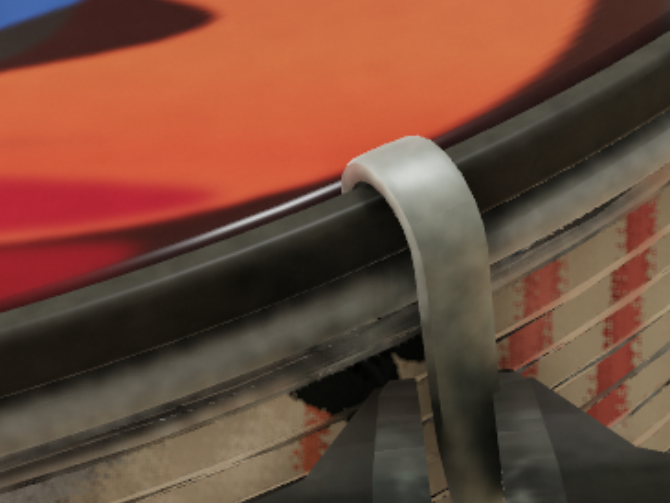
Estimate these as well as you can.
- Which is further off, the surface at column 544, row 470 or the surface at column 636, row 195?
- the surface at column 636, row 195
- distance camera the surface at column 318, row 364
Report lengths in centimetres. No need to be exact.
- 13 cm
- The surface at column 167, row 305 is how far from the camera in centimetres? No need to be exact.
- 11 cm
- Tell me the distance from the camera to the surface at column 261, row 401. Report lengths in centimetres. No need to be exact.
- 13 cm
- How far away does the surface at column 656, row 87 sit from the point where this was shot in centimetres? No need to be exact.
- 13 cm
